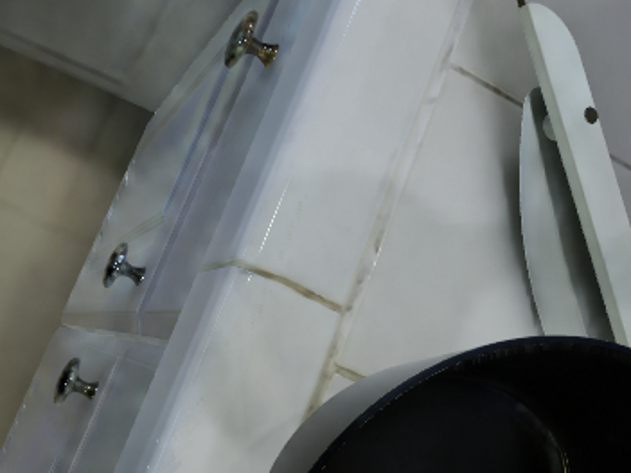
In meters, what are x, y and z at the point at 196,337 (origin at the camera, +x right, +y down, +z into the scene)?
(-0.038, 0.032, 0.245)

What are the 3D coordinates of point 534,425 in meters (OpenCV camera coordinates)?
(0.048, 0.041, 0.176)

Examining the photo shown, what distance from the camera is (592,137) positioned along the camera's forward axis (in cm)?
24.7

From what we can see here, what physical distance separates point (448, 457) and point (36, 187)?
1.021 m

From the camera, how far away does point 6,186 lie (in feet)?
3.522

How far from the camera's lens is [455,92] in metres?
0.277

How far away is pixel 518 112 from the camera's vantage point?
0.939 feet

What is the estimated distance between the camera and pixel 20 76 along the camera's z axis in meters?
1.096

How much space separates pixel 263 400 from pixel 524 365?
10.3 centimetres

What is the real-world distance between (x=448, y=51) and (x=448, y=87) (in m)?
0.013

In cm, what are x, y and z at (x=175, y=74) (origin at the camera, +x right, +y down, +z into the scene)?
(-16.3, -18.7, 90.3)

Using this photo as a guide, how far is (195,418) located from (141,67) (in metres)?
0.748

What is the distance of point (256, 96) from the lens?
0.402 meters

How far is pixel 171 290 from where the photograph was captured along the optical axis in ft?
1.246

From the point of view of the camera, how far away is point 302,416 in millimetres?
246

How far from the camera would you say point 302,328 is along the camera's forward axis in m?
0.248
